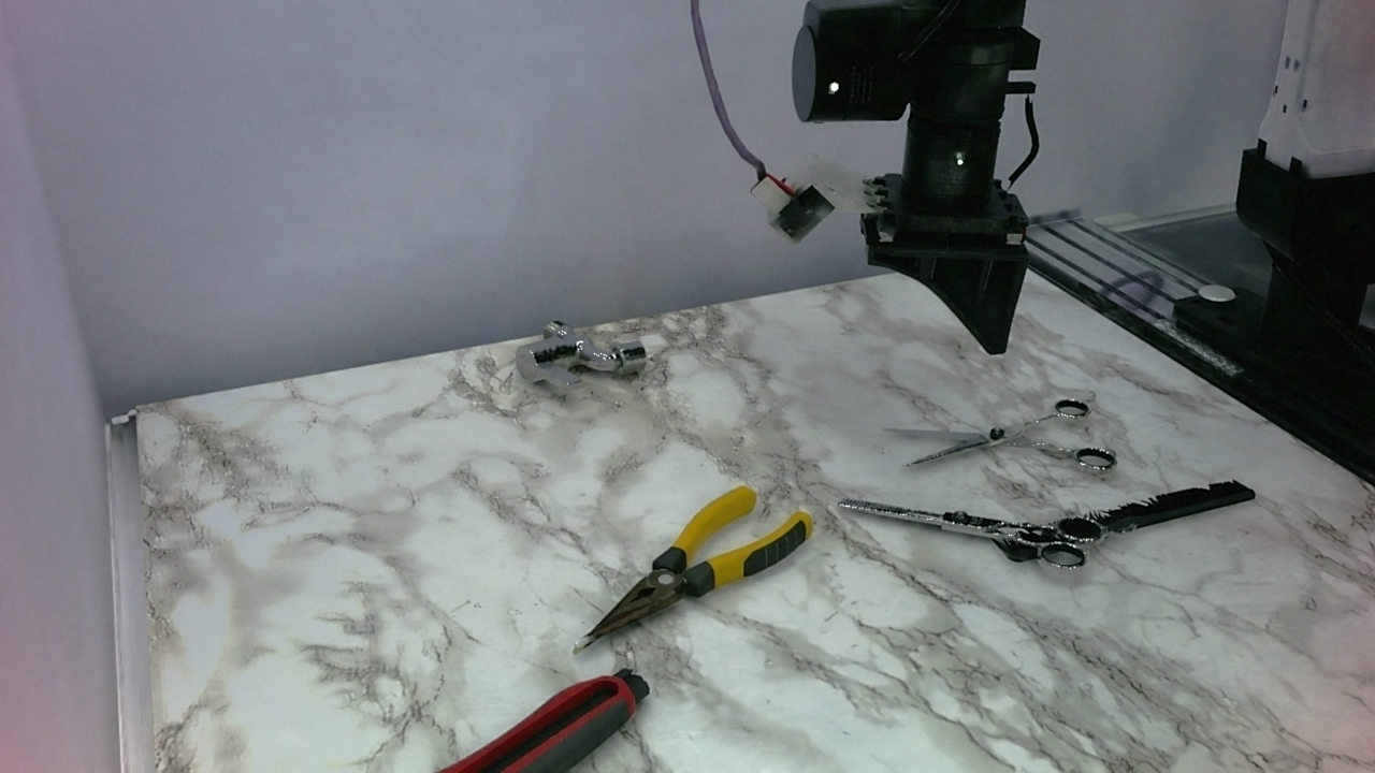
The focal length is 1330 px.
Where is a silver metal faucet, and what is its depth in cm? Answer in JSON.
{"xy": [547, 352], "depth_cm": 93.8}
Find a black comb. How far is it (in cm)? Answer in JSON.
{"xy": [1235, 491], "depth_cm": 80.8}
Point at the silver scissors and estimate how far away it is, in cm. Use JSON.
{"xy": [972, 523], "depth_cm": 77.1}
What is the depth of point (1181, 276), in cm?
110.6
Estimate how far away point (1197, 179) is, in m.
1.268
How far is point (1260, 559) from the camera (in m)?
0.752
